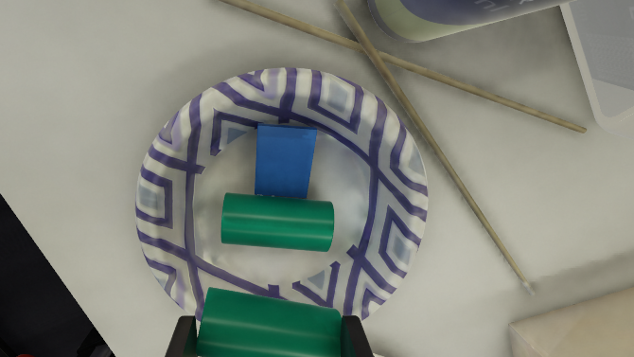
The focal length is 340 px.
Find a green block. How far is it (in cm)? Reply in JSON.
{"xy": [310, 347], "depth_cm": 14.2}
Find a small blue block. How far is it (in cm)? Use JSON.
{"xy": [290, 160], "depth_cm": 18.0}
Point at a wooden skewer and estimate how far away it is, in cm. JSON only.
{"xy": [417, 121], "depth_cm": 18.6}
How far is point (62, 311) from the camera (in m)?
1.13
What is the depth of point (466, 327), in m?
0.24
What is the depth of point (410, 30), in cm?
15.2
